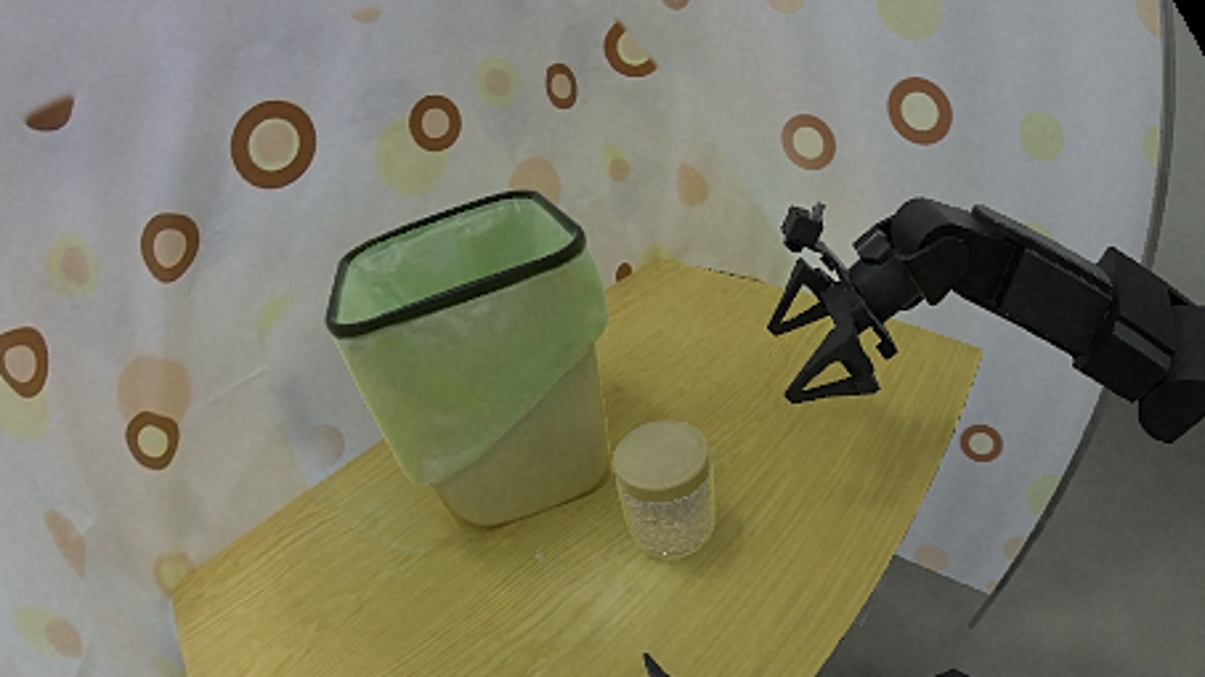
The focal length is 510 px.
- What would a ruler say the trash bin is, lengthwise? No need to be exact. Use a full sentence.
- Measured end to end, the trash bin is approximately 35 cm.
- I want to know how far the beige jar lid at (x=662, y=463) is from the trash bin at (x=479, y=373). No need to be exact. Use a full sentence.
- Going straight from the beige jar lid at (x=662, y=463) to the trash bin at (x=479, y=373) covers 17 cm.
- Give me the width of the trash bin, please. No need to be exact. Use a full sentence.
- Width-wise, the trash bin comes in at 21 cm.
- Can I get the width of the beige jar lid? No need to be exact. Use a full sentence.
- Width-wise, the beige jar lid comes in at 8 cm.
- how far away is the trash bin from the camera in this shot
No need to be exact. Use a full sentence.
- From the lens, the trash bin is about 41 cm away.
